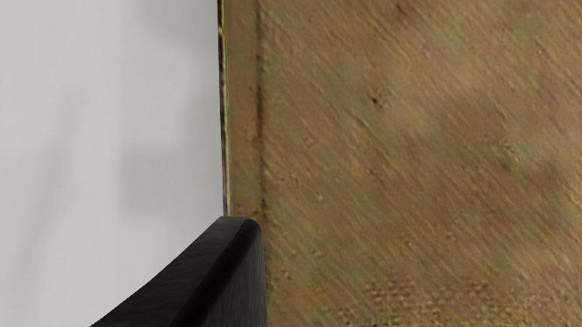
Prompt: How far am I from the point at (521, 320), measured at the fingertips (centimeters)? Round it. Just the number.
Response: 17

Prompt: Should the TCP slide left or right to align with the point at (491, 158)?
Response: right

Prompt: How far must I push the gripper forward so the fingertips line up with the point at (491, 158) (centimeters)? Round it. Just the number.
Response: 15

